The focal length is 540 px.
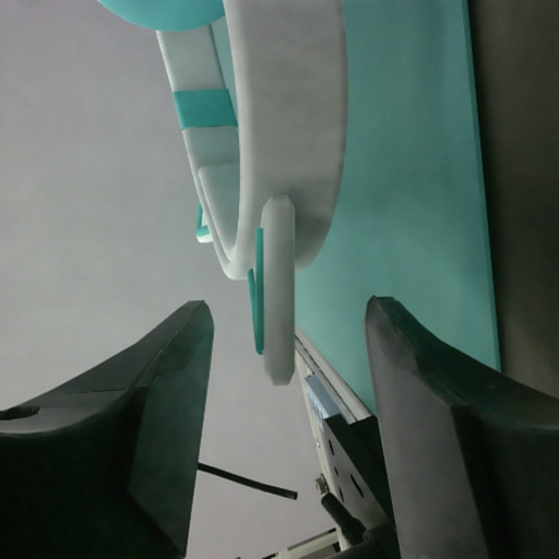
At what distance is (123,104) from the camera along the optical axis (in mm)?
418

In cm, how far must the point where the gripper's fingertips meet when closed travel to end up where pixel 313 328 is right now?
23.4

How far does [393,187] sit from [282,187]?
61mm

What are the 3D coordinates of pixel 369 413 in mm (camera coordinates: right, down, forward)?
(57, 85, 342)

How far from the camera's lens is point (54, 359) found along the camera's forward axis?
1.546 ft

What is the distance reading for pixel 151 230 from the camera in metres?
0.457

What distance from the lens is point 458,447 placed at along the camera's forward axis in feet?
0.233

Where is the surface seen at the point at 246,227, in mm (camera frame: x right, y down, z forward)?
(-9, -14, 150)

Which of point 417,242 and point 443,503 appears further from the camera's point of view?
point 417,242

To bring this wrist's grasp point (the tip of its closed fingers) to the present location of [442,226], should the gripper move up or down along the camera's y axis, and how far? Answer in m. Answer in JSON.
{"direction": "up", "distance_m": 0.020}

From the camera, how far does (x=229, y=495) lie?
1.897 feet

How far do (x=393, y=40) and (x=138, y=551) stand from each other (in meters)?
0.146

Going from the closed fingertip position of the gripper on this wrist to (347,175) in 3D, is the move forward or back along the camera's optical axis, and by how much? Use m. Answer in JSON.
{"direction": "forward", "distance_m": 0.083}

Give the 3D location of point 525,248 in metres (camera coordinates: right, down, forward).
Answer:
(0.062, -0.008, 0.135)

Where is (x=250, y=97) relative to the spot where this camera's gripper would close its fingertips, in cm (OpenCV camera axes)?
(-0.8, -4.6, -1.7)

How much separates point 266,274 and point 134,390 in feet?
0.196

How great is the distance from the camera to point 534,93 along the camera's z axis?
116 millimetres

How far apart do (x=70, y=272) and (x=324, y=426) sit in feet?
0.869

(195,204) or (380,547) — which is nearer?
(380,547)

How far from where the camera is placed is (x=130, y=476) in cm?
7.8

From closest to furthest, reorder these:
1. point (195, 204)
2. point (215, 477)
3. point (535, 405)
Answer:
1. point (535, 405)
2. point (195, 204)
3. point (215, 477)

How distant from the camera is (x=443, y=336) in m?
0.185

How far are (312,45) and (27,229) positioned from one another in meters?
0.369

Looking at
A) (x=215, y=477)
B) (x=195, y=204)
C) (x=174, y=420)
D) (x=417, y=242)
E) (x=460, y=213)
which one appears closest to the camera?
(x=174, y=420)

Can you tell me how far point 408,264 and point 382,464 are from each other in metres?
0.120

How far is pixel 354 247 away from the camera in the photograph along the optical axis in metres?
0.244

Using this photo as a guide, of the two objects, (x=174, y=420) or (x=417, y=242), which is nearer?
(x=174, y=420)
